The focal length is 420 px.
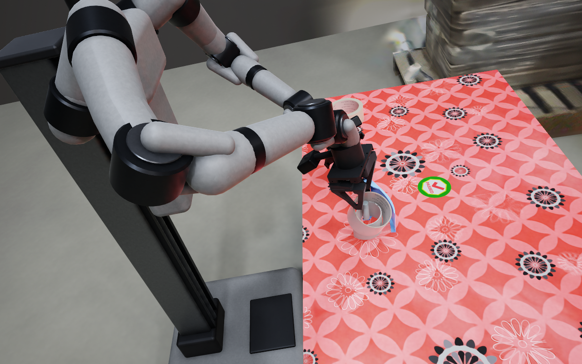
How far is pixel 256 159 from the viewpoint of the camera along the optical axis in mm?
546

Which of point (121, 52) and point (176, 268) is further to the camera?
point (176, 268)

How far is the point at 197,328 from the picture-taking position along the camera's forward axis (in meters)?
1.31

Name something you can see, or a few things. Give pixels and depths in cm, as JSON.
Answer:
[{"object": "grey hollow cylinder", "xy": [355, 226], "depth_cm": 87.1}]

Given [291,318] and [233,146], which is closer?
[233,146]

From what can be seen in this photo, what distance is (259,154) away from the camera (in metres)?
0.55

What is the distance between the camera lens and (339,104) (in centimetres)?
126.8

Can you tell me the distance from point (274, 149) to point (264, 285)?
1.05 meters

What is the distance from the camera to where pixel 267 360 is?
1314 millimetres

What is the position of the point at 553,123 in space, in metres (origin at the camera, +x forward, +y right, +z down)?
(2.081, 1.301, -0.292)

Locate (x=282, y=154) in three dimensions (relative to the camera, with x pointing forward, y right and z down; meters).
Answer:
(0.596, -0.012, -0.038)

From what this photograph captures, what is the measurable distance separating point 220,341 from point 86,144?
2.629ft

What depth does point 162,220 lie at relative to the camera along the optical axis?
1.07m

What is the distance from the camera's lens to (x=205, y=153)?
48.9 centimetres

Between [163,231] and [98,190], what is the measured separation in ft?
0.71

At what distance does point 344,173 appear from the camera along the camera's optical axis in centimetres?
78.1

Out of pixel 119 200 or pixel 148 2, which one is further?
pixel 119 200

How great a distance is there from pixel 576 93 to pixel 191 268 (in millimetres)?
2107
